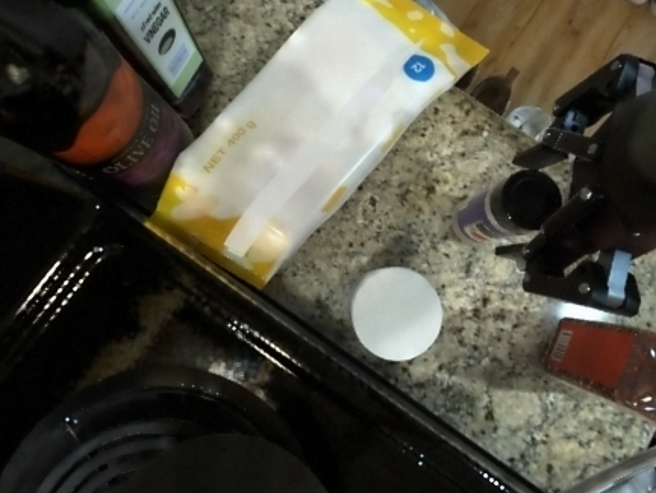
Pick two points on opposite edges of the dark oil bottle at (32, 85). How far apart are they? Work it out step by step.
True size ≈ 8.0 cm
Edges: (1, 136), (81, 8)
Size in the image = √((81 - 1)² + (136 - 8)²) = 151 px
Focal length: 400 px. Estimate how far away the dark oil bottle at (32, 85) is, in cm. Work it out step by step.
Distance = focal length × true size / size in the image = 400 × 8.0 / 151 = 21.2 cm
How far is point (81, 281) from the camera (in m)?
0.309
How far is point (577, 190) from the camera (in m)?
0.230
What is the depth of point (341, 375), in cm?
30.1
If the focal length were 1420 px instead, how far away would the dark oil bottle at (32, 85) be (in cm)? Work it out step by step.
Distance = focal length × true size / size in the image = 1420 × 8.0 / 151 = 75.2 cm
